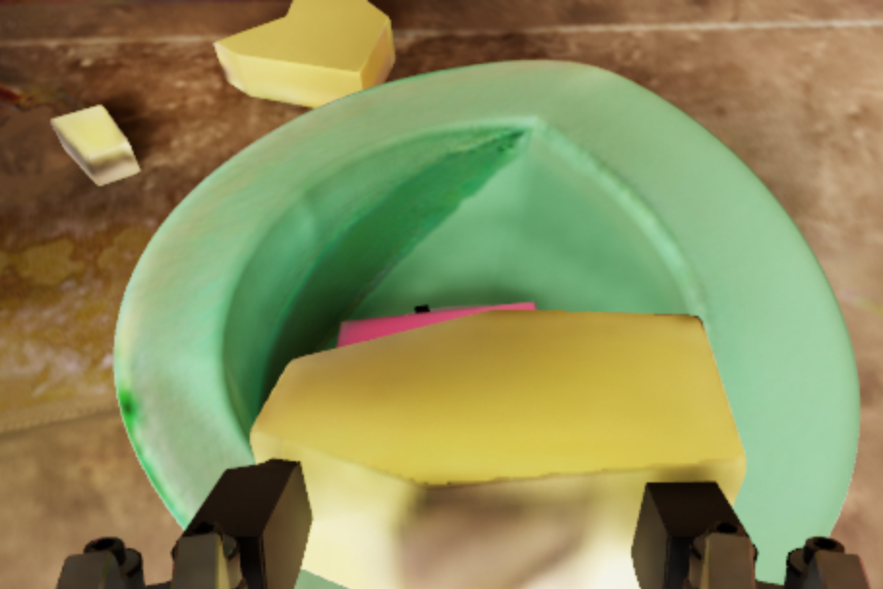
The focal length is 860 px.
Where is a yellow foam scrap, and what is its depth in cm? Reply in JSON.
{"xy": [397, 454], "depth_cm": 15.4}
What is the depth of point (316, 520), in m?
0.174
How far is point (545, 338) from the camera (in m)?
0.175
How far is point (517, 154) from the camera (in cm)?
32.2
